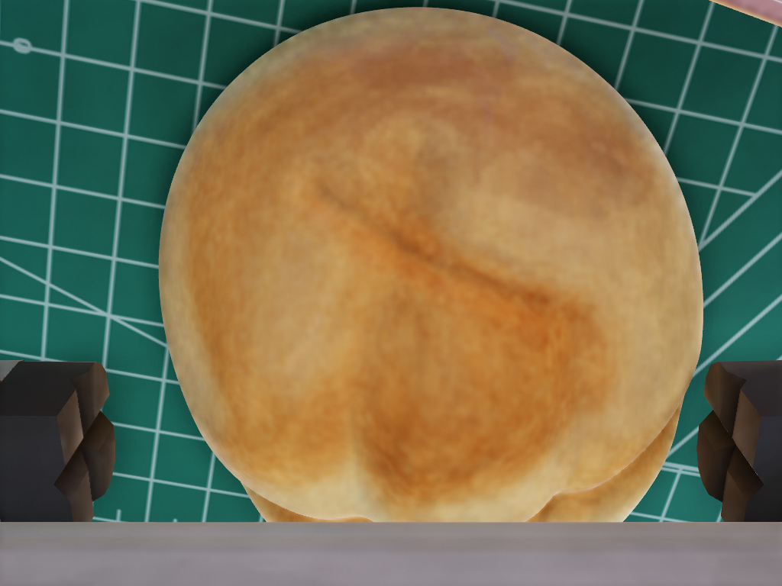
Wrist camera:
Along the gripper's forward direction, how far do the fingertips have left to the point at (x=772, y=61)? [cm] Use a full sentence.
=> Only counting the approach direction, the point at (x=772, y=61) is forward of the fingertip plane by 2.9 centimeters.
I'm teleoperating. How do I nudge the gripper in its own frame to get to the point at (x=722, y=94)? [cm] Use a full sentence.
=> Along the gripper's own axes, the point at (x=722, y=94) is offset from the fingertips by 4.7 centimeters to the right, 3.6 centimeters up and 2.9 centimeters forward.
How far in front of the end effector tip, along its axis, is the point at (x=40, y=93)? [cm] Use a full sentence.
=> For the fingertips to be even with the point at (x=40, y=93), the arm must advance 2.9 centimeters.
